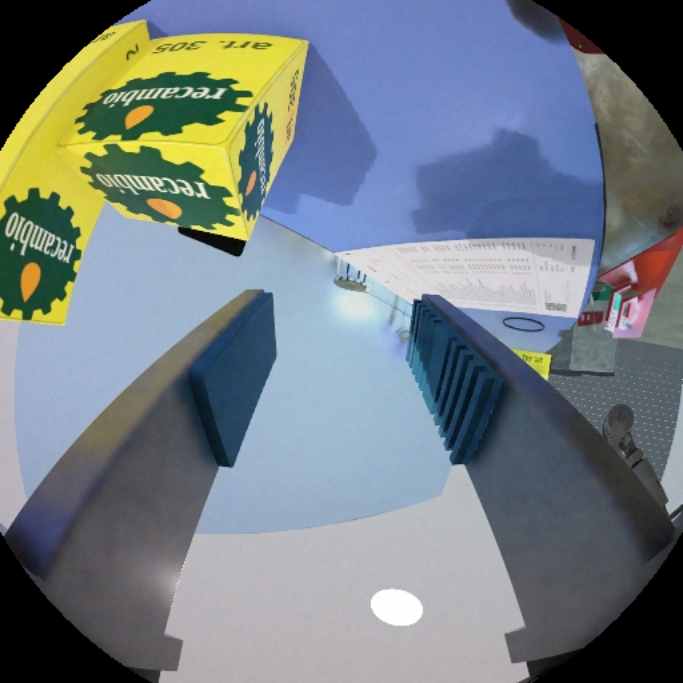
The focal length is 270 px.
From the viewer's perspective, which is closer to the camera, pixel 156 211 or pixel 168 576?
pixel 168 576

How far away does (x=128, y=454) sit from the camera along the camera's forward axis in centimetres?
2.0

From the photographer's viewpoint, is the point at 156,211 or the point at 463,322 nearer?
the point at 463,322

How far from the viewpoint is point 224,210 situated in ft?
0.321

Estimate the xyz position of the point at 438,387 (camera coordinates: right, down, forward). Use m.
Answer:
(0.021, 0.010, 0.056)

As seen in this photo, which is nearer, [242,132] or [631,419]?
[242,132]

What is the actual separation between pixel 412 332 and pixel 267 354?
0.141 feet

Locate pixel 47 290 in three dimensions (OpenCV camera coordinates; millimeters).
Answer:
(-138, -24, 70)

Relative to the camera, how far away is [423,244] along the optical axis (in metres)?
0.243

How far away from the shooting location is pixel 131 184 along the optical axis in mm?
77

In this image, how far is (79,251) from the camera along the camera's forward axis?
8.7 centimetres

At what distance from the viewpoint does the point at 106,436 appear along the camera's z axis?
0.020 meters

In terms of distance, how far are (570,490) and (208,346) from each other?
56 mm

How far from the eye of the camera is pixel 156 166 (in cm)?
6.5

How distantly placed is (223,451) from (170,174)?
0.095 m

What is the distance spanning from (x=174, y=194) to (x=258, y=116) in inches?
1.89

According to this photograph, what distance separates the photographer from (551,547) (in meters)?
0.018

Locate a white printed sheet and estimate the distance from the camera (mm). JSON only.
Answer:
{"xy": [548, 268], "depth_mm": 196}
